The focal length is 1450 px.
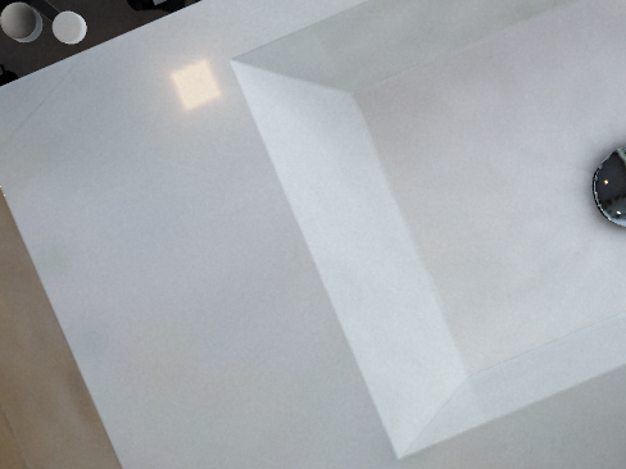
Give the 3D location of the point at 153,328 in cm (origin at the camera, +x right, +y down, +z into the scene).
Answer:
(-12.1, 7.1, 109.1)

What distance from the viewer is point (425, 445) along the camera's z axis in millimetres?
1114

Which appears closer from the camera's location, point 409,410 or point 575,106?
point 409,410

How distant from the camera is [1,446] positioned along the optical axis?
1.209 meters

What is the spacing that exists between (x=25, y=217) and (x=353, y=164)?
273 millimetres

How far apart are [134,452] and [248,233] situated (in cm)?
18.8

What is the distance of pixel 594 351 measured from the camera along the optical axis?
46.05 inches

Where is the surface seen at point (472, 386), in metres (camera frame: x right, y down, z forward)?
(0.131, 0.125, 1.204)

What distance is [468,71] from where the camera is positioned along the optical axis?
1220 millimetres

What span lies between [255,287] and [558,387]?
24.4 cm

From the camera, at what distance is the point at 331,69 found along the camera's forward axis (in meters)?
1.163

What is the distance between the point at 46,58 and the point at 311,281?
955 mm

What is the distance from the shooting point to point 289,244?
1095 millimetres

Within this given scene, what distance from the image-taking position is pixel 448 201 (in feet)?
4.019

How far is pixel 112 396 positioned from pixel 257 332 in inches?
4.73

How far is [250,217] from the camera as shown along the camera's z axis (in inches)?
43.00

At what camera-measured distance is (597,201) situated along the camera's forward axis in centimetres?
122.6

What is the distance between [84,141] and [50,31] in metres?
0.900

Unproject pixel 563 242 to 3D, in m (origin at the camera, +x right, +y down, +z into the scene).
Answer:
(0.210, 0.007, 1.237)
